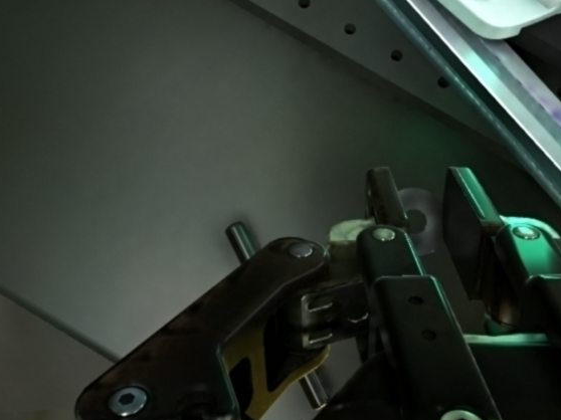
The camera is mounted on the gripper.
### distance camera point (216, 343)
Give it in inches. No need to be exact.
The depth is 4 in.

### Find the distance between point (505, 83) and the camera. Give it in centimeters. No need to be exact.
Its depth is about 25 cm.

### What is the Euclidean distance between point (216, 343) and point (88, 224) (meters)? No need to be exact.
I get 0.20 m.

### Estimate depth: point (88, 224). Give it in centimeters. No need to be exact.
Approximately 28 cm.

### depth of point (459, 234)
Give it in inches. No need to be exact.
The camera is 6 in from point (459, 234).

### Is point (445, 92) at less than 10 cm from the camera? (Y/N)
N

